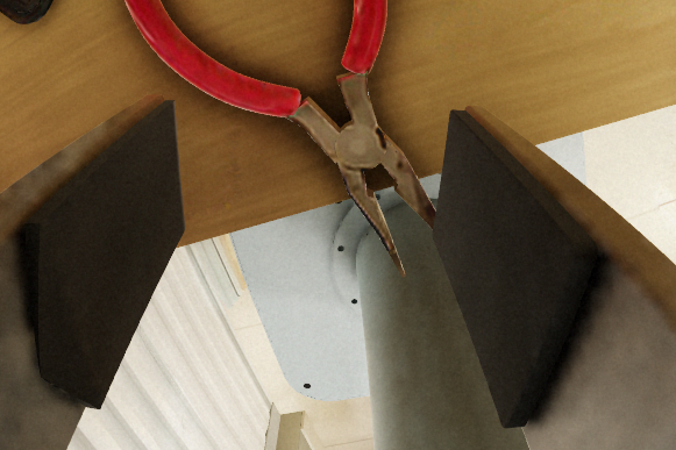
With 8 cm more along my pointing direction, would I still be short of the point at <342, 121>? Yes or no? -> no
